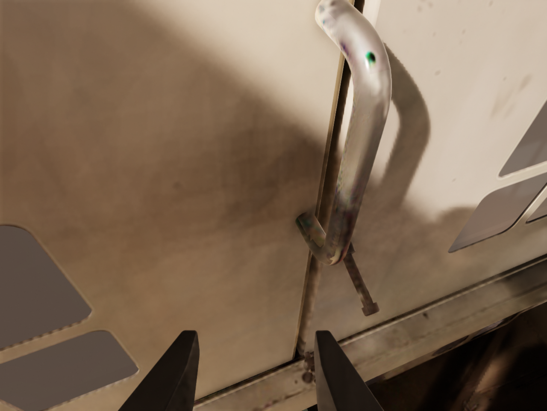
Is the spot at (x=494, y=394) less than 500 mm from the camera? (Y/N)
Answer: N
What is the depth value of the spot at (x=533, y=173)?
Answer: 315 mm
Estimate the distance from the camera to the spot at (x=477, y=132).
Answer: 237 mm
Guess how far the spot at (x=31, y=23) is from the lens.
Answer: 108 mm
Could you estimate how far the spot at (x=340, y=374) is from the camera?
Answer: 101 mm
Where along the depth axis is the spot at (x=316, y=294), counting from the camera?
Answer: 328 mm
How far from the camera would you say the spot at (x=332, y=81) is?
Answer: 164 mm
